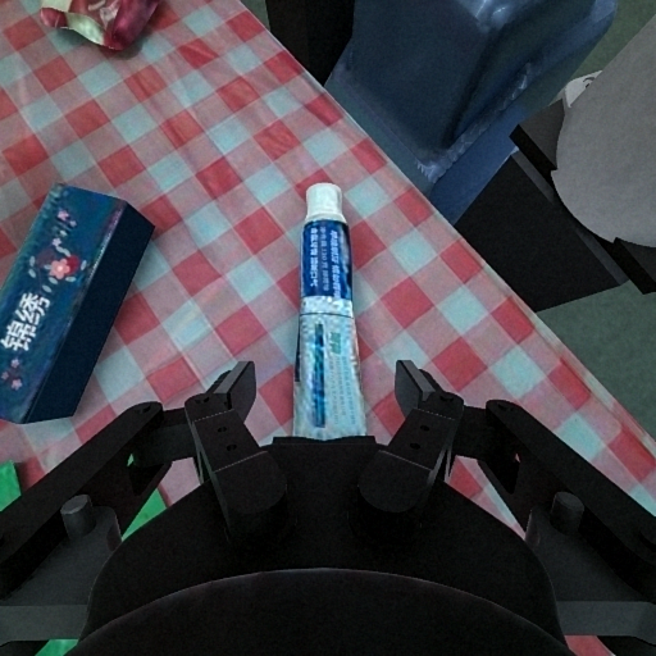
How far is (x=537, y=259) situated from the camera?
11.09 inches

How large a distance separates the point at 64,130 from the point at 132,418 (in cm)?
31.2

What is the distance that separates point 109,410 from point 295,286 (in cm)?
16.6

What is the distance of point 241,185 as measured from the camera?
243 mm

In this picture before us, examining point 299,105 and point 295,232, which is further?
point 299,105

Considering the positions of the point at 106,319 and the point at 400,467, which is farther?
the point at 106,319

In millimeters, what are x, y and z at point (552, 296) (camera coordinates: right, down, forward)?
(228, -32, 289)

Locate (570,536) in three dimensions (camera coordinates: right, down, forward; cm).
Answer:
(5.3, 4.6, 6.3)

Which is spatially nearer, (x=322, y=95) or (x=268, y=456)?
(x=268, y=456)

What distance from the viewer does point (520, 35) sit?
0.914 feet

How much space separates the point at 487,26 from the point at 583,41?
0.638ft

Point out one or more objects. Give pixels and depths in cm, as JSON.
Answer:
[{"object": "dark blue box", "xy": [78, 247], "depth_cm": 19.3}]

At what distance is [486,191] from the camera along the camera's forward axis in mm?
292

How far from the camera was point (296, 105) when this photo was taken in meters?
0.257

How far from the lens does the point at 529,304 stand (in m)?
0.322

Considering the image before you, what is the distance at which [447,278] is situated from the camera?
0.227m

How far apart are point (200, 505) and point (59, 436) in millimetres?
226

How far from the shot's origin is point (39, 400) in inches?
7.09
